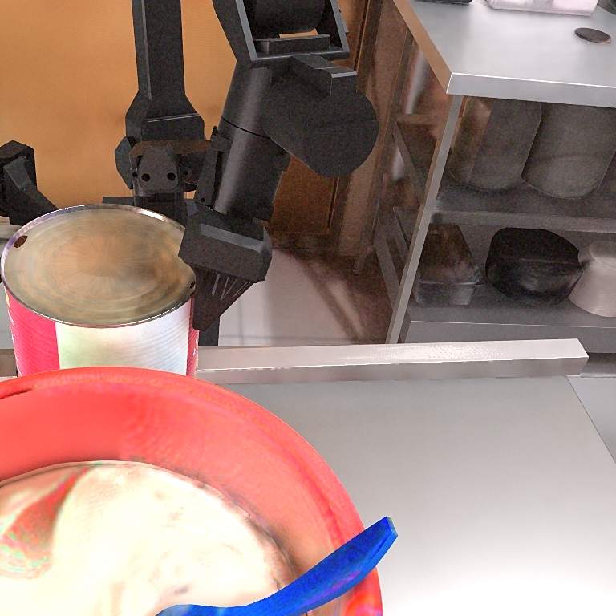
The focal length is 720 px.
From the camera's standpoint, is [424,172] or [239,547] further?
[424,172]

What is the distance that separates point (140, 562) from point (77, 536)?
56 mm

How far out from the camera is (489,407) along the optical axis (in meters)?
0.699

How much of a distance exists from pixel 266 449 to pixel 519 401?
33.4cm

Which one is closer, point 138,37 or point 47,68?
point 138,37

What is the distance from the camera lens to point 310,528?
1.487 feet

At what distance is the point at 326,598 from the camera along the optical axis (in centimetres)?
39.3

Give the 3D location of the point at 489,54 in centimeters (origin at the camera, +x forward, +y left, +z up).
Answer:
(133.6, -33.8, 47.3)

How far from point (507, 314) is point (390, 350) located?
115.9cm

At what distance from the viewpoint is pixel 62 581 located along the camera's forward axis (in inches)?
18.85

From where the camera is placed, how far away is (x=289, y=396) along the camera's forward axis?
676 mm

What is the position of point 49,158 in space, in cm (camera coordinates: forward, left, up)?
(201.2, 72.5, 42.0)

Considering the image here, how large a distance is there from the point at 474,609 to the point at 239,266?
1.016 ft

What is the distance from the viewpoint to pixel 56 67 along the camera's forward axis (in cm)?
185.2

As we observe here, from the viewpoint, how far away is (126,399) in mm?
494

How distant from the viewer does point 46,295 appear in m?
0.527

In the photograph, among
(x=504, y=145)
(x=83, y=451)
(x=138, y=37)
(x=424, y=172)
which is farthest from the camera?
(x=424, y=172)
